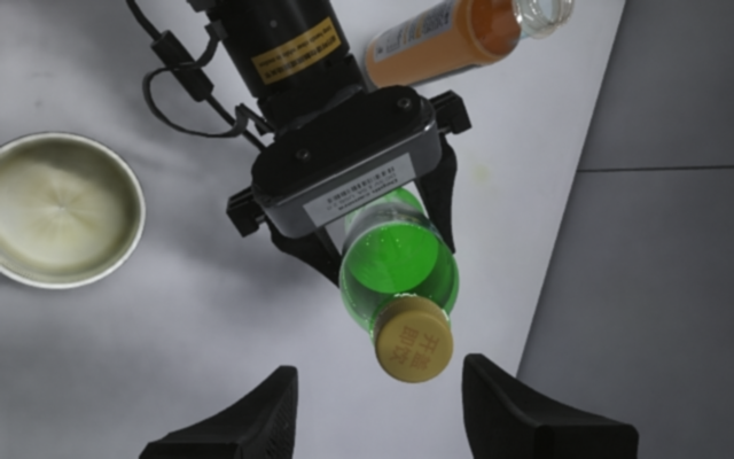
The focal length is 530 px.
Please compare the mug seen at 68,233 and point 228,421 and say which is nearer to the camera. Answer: Point 228,421 sits closer.
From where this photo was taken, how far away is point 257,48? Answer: Close to 9.6 in.
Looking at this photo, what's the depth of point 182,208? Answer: 15.6 in from the camera.
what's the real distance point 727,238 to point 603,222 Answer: Straight line: 4.8 in.
